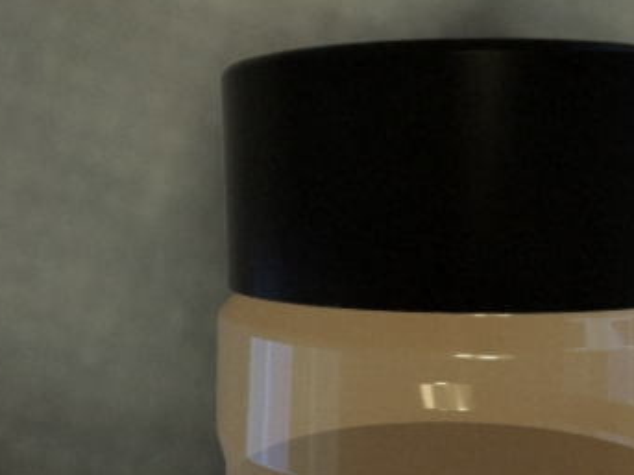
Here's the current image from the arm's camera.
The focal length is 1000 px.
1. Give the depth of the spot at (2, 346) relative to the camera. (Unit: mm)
about 118 mm
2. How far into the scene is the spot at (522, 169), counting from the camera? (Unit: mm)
about 71 mm
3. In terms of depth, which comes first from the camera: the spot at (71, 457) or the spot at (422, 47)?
the spot at (422, 47)
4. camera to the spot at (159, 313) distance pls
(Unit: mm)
about 116 mm
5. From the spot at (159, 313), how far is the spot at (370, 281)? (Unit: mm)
about 48 mm
